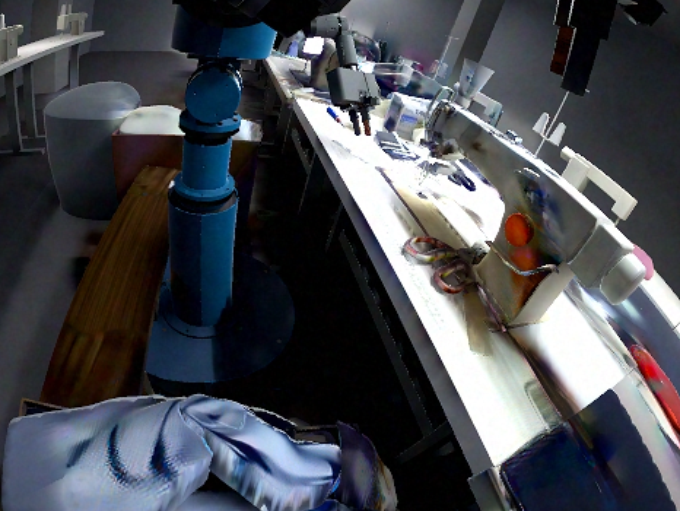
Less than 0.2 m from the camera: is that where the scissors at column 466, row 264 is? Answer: No.
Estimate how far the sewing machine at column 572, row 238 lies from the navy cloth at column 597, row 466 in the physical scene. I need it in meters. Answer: About 0.315 m.
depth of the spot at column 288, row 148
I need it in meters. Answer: About 2.272 m.
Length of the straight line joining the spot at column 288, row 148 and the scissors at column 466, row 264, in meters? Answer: About 2.002 m.
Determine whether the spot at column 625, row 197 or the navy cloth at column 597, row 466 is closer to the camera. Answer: The navy cloth at column 597, row 466.
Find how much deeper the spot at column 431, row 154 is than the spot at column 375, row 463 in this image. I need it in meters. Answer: About 0.240 m.
